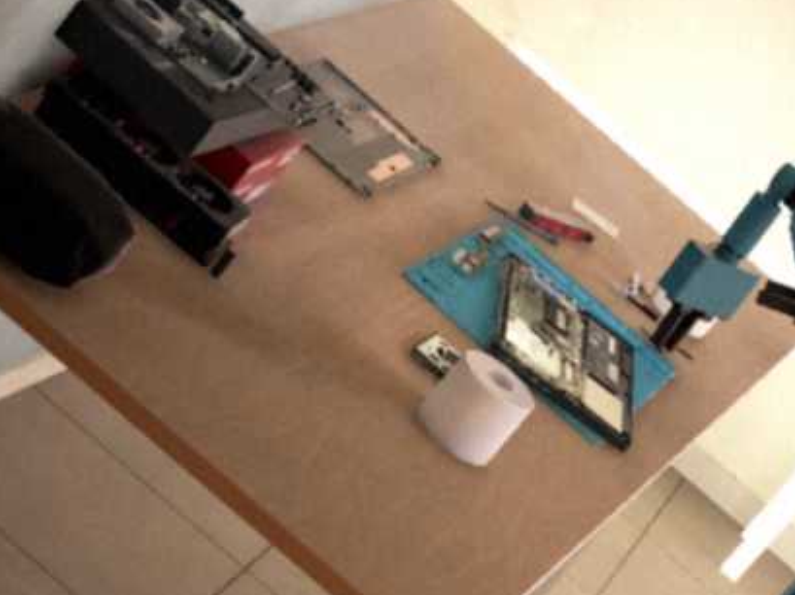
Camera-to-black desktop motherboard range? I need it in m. ~4.04 metres
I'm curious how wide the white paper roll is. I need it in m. ~0.11 metres
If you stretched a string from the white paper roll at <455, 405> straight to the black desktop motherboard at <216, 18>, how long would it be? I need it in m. ~0.60 metres
